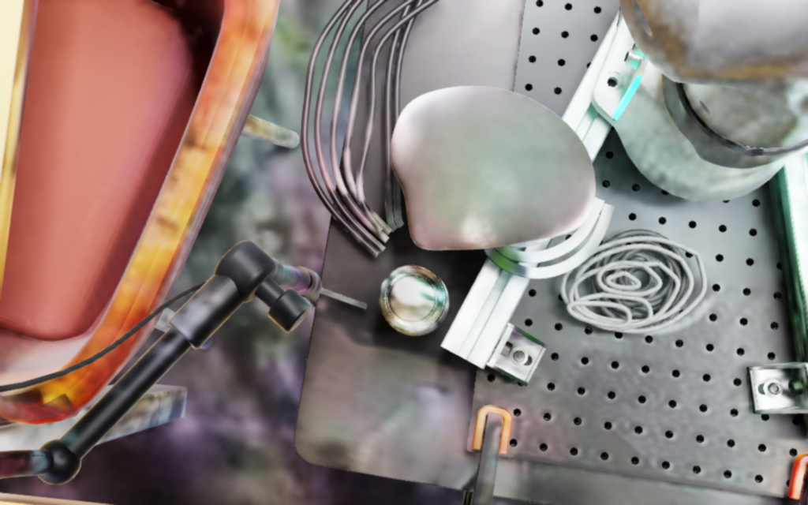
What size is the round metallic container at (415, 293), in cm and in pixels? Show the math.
True span ≈ 5.5 cm
Edges: (389, 324), (437, 276)
Span in pixels = sqrt((437 - 389)^2 + (324 - 276)^2) = 68 px
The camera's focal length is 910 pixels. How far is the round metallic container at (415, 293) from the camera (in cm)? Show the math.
Depth = focal length * true span / span in pixels = 910 * 5.5 / 68 = 73.6 cm
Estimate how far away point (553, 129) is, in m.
0.70
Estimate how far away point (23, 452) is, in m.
0.49
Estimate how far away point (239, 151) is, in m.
1.59
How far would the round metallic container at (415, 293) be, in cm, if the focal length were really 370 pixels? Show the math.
Depth = focal length * true span / span in pixels = 370 * 5.5 / 68 = 29.9 cm
